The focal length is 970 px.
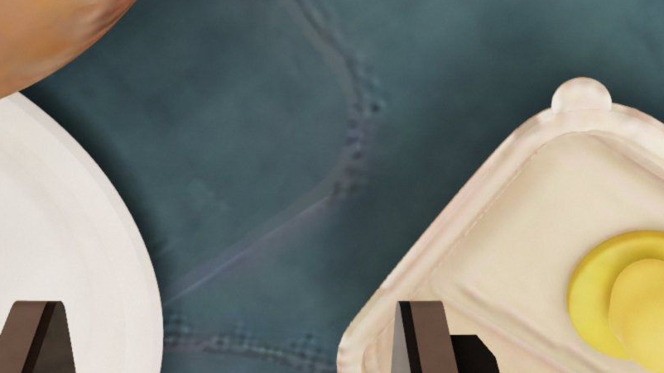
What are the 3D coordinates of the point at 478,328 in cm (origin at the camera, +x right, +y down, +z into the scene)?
(5.1, 5.0, 34.0)

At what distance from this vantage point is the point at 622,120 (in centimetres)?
25.2

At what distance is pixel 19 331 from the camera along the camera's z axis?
0.14m

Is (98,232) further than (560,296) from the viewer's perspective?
No

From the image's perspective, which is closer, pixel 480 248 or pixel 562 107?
pixel 562 107

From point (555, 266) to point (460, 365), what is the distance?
7.73 inches

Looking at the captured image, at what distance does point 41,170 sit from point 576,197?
173 mm

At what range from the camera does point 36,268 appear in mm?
342

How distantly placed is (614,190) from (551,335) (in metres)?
0.06

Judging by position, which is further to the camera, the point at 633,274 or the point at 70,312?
the point at 70,312

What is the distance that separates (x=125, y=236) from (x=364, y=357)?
8.7 centimetres

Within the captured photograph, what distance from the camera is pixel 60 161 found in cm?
30.4

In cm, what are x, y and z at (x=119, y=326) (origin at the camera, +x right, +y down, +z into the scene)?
(-7.3, 4.8, 33.3)

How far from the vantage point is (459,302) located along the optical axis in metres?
0.34

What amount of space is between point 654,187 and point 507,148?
0.08 meters

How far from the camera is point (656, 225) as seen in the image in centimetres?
32.2

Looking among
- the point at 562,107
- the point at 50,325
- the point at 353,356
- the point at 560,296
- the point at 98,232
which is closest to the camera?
the point at 50,325

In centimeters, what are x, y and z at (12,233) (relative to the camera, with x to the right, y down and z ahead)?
(-11.2, 1.6, 33.6)

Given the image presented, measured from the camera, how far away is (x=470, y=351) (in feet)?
0.48

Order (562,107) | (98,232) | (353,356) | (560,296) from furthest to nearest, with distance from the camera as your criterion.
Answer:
(560,296)
(98,232)
(353,356)
(562,107)

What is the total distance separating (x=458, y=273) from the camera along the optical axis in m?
0.33

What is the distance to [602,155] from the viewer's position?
0.31m
